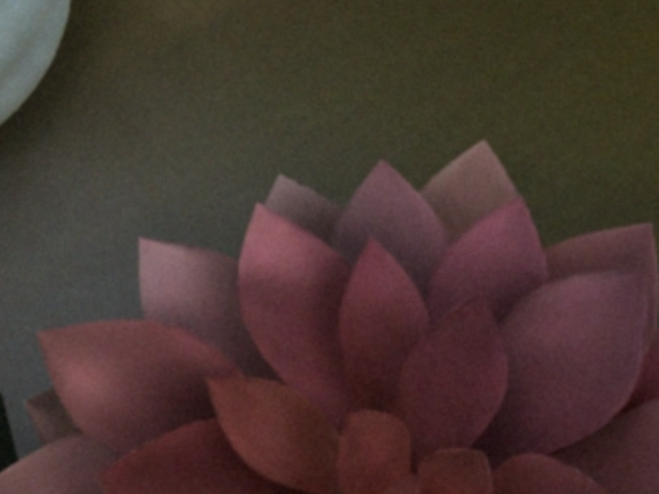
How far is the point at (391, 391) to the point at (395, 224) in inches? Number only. 0.6
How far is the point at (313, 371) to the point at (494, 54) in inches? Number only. 3.5
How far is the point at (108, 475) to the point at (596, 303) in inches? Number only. 1.6
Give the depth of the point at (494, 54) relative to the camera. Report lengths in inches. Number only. 6.5
